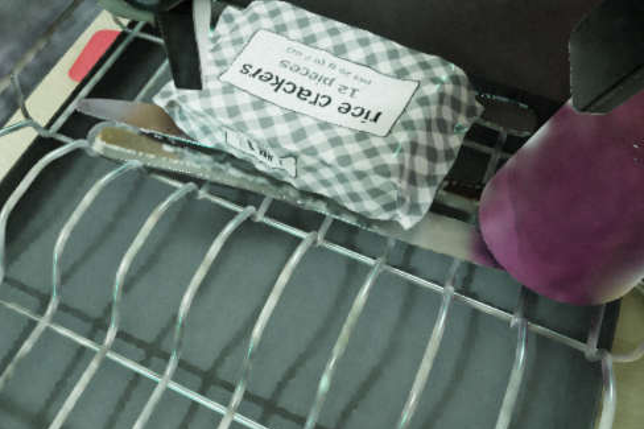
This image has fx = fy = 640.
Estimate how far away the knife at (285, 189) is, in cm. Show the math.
True size ≈ 20.1 cm
Edge pixels: (88, 132), (489, 248)
Size in the image = √((489 - 88)² + (248 - 132)²) = 417 px
Distance = focal length × true size / size in the image = 640 × 20.1 / 417 = 30.8 cm
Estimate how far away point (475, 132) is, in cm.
36.4
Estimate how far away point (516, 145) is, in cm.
35.8
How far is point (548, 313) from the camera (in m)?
0.305
